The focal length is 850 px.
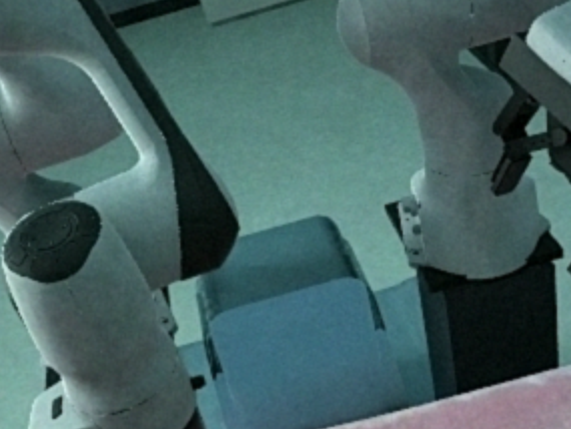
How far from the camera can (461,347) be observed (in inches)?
43.99

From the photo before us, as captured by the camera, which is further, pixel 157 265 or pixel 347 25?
pixel 347 25

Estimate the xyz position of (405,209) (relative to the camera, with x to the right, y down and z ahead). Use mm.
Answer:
(158, -6, 1144)

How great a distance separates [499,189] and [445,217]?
0.35m

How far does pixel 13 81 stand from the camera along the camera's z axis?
0.85 meters

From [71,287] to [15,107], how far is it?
1.321 ft

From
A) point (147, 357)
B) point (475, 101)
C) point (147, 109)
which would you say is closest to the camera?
point (147, 357)

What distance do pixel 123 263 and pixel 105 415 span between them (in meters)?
0.11

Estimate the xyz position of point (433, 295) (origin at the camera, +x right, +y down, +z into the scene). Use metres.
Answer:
(0.195, 0.108, 1.138)

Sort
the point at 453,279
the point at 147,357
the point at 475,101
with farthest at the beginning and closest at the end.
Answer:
the point at 453,279 > the point at 475,101 > the point at 147,357

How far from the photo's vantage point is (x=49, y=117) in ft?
2.87

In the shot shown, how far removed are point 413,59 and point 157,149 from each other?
0.38 meters

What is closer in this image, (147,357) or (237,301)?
(147,357)

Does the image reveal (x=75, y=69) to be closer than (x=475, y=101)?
Yes

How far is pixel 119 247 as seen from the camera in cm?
55.7

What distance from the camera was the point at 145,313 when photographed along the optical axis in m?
0.57

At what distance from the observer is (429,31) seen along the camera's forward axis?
2.961 feet

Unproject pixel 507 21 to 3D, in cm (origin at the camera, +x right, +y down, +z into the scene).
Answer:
(23.0, -20.0, 91.6)

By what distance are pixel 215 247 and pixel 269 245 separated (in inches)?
21.27

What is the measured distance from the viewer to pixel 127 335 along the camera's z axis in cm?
55.8

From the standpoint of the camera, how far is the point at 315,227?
46.95 inches

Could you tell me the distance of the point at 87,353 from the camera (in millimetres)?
550

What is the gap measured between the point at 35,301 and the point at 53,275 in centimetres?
2.2
